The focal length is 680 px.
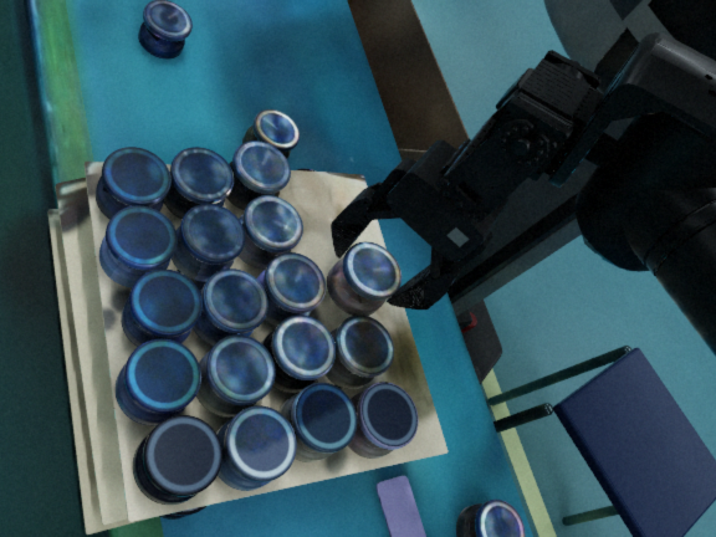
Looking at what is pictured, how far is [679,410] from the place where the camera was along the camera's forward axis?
4.401 ft

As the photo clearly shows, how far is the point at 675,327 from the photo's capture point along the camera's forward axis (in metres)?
2.253

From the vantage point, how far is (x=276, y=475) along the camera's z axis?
1.785 ft

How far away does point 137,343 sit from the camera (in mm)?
575

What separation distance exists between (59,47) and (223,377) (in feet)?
1.600

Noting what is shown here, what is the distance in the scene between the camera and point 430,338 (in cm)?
86.2

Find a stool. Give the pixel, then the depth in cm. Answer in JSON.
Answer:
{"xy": [647, 439], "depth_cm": 126.4}

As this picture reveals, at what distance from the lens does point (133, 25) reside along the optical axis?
0.860m

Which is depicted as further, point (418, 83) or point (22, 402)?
point (418, 83)

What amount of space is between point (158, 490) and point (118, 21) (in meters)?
0.607

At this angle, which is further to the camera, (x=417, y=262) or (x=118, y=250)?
(x=417, y=262)

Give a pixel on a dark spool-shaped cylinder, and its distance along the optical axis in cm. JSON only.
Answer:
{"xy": [187, 458], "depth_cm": 51.6}

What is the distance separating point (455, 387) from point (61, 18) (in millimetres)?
662

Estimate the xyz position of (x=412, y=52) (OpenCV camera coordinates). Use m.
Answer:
(0.141, -0.567, 1.793)

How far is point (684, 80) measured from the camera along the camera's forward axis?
0.398 metres

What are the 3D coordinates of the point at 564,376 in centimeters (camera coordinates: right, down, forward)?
(45.6, 23.8, 152.5)

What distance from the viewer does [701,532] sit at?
74.73 inches

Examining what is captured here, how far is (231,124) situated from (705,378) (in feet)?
6.290

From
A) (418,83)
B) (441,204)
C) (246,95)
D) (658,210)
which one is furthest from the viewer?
(418,83)
